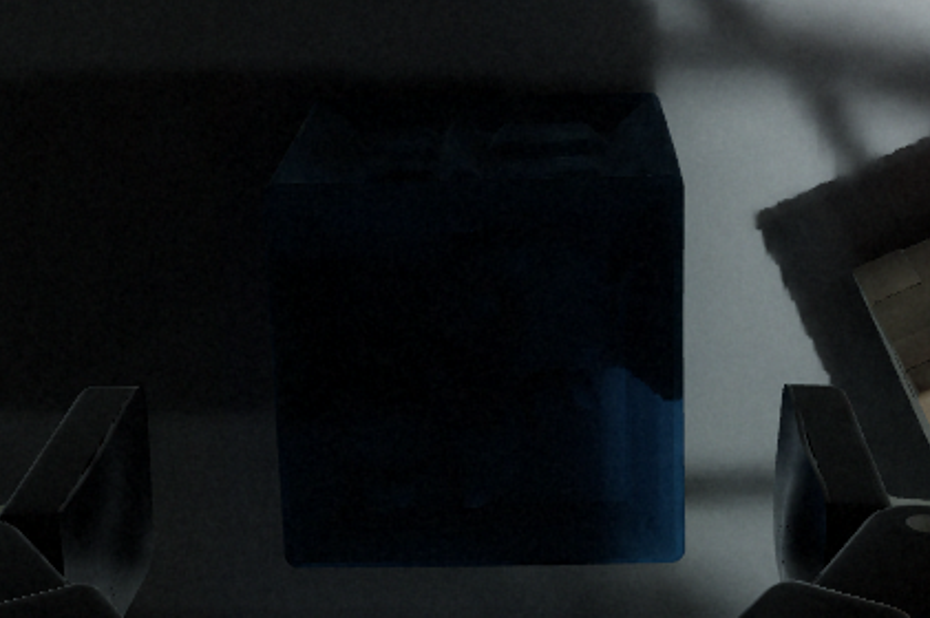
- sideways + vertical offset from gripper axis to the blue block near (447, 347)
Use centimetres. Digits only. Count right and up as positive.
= [-0.3, 0.2]
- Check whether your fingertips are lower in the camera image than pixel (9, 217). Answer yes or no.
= Yes
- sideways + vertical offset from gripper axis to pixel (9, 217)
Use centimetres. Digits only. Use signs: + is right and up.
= [-7.4, 0.4]
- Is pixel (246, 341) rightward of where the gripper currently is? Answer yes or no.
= No
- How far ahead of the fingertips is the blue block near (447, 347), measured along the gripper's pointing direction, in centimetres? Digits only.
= 2.5
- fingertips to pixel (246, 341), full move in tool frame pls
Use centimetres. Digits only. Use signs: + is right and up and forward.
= [-3.8, -1.6, 7.6]
